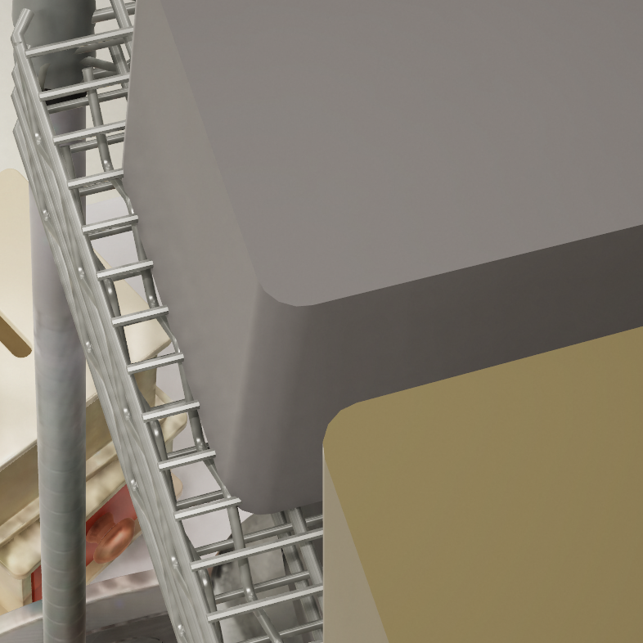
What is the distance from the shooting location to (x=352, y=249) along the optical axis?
2.961 ft

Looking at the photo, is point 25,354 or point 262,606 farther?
point 25,354

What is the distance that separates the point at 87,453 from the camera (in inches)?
67.06

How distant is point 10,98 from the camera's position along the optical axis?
116.07 inches

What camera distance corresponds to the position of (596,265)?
0.93 metres

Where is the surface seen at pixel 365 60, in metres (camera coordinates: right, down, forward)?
(0.014, -0.085, 0.937)

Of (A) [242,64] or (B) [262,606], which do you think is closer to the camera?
(A) [242,64]

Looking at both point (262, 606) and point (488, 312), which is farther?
point (262, 606)

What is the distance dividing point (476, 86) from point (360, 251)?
0.244 feet

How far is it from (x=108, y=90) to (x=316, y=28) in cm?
203.7

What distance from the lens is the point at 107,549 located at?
174.4 centimetres

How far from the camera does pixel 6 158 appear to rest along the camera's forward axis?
2914 millimetres

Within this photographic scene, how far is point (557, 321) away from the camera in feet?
3.14

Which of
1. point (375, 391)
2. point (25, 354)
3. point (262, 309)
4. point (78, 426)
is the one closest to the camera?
point (262, 309)

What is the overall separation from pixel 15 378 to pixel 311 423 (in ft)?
2.22

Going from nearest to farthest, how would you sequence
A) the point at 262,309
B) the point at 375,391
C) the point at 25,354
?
the point at 262,309 < the point at 375,391 < the point at 25,354

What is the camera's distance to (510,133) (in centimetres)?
92.8

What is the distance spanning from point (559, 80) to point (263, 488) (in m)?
0.18

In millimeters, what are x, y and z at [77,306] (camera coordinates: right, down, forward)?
(-94, -6, 1107)

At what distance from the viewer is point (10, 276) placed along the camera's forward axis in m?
1.65

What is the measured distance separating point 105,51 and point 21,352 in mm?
1282

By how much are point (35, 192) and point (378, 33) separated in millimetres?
245

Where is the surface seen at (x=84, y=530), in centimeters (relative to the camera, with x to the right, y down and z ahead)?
(-13.0, 11.5, 157.7)
